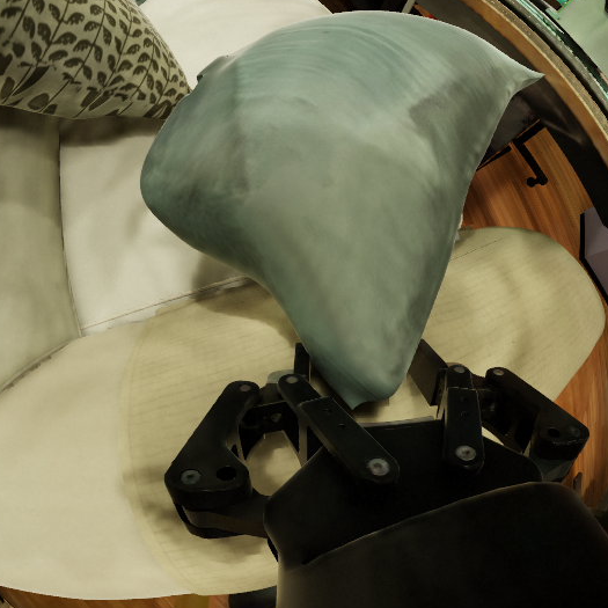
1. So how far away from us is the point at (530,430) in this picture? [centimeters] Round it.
9 centimeters
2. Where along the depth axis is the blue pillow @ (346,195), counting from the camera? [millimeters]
121 millimeters
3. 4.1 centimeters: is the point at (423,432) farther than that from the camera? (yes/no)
yes
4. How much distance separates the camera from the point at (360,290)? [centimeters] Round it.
12 centimeters
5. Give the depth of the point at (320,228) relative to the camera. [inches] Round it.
5 inches
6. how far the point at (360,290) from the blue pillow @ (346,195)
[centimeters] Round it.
4 centimeters
